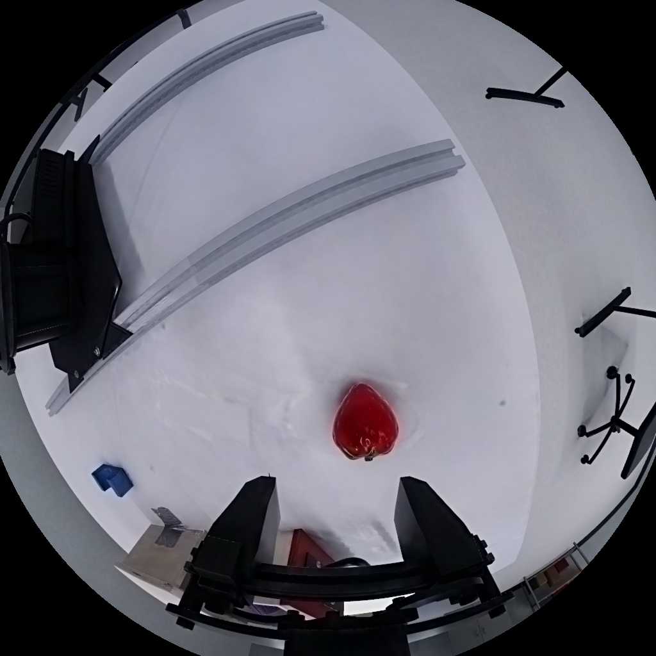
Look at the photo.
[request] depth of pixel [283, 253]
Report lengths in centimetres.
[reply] 14.3 cm.
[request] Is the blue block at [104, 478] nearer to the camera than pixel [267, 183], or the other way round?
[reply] Pixel [267, 183].
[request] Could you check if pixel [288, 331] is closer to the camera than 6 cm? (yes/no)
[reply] No.
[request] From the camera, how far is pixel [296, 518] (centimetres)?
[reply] 17.9 cm.
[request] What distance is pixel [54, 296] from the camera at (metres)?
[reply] 0.104 m.
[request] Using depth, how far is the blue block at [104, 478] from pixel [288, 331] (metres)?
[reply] 0.344 m.
